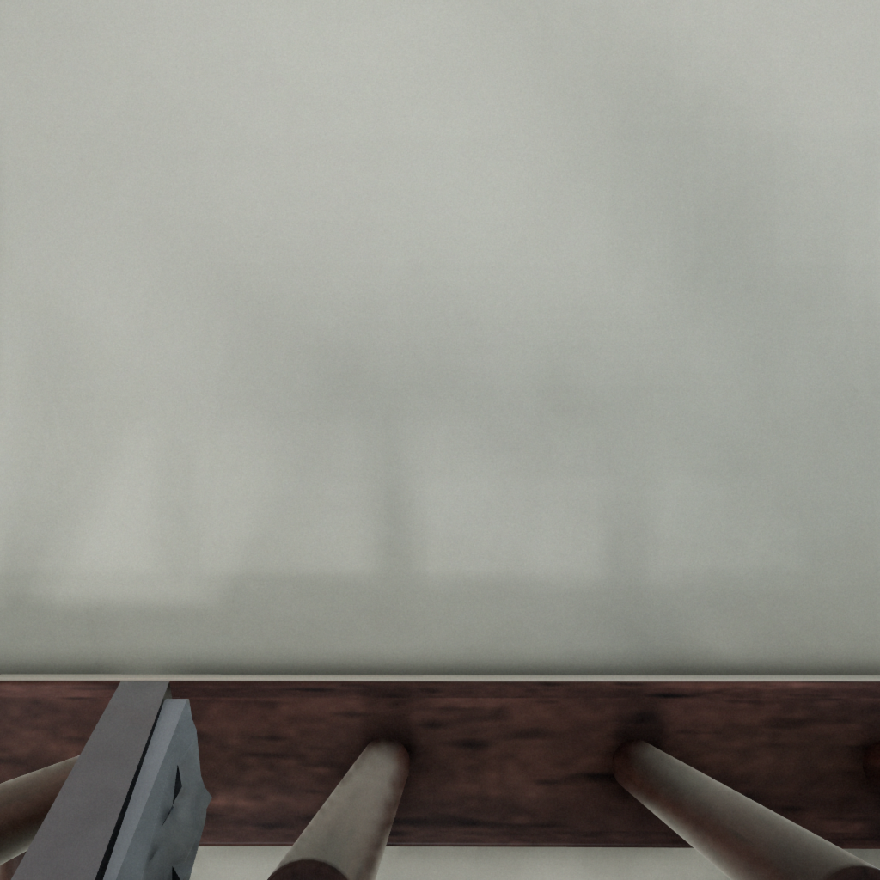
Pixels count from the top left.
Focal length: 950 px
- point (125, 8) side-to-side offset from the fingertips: 7.3 cm left
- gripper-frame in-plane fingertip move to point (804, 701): 4.5 cm right, 3.4 cm down
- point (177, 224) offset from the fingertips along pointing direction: 11.3 cm
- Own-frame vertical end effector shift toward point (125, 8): Up
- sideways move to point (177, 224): 6.0 cm left
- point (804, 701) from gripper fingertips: 7.2 cm
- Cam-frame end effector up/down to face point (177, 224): Up
